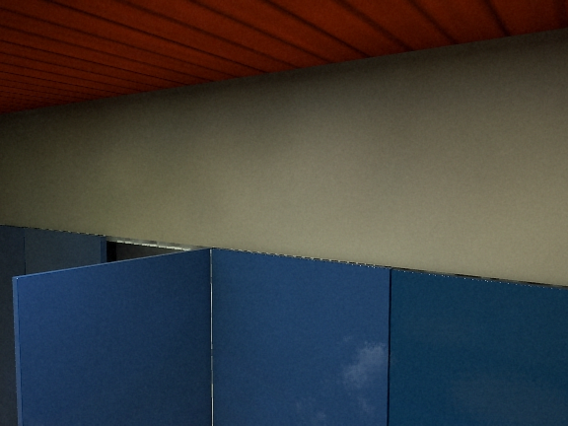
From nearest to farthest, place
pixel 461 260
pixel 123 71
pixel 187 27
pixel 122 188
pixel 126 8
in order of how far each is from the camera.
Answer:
pixel 126 8
pixel 187 27
pixel 461 260
pixel 123 71
pixel 122 188

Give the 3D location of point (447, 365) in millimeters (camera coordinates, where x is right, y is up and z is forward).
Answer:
(287, -268, 808)

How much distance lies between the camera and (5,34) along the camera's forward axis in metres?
0.758

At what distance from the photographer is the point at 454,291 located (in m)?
0.794

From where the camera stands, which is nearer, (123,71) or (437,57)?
(437,57)

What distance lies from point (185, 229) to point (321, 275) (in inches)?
16.46

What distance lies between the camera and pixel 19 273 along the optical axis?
1641 millimetres

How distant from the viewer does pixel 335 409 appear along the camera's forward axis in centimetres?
94.3

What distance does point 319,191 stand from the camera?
960 millimetres

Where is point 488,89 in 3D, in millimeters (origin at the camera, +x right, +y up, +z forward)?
(342, 206, 765)

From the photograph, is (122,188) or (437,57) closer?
(437,57)

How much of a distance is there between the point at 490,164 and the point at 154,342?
758 mm

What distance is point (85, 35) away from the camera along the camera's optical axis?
30.09 inches

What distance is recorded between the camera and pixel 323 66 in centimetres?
93.7

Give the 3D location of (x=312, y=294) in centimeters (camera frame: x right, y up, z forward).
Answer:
(5.9, -16.9, 95.9)

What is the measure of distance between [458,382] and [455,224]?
0.275 meters

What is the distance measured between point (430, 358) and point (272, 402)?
0.392 metres

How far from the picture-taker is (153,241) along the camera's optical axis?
1307mm

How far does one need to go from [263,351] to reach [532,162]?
66.7cm

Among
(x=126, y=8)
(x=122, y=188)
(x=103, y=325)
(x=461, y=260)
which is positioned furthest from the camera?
(x=122, y=188)

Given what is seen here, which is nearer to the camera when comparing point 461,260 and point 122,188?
point 461,260

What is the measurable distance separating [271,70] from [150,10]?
38.0 cm

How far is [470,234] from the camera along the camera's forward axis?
0.794 meters
